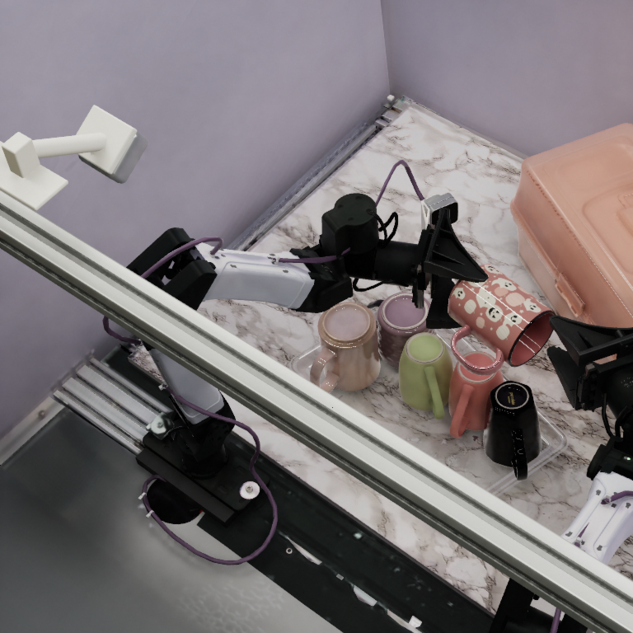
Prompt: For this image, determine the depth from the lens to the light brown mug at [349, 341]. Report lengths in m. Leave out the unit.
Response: 1.99

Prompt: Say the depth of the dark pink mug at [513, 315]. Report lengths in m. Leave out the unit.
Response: 1.73

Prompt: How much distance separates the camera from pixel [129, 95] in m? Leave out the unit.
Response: 1.96

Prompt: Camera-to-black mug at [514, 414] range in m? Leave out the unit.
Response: 1.89

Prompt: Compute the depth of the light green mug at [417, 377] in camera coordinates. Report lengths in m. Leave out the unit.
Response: 1.99

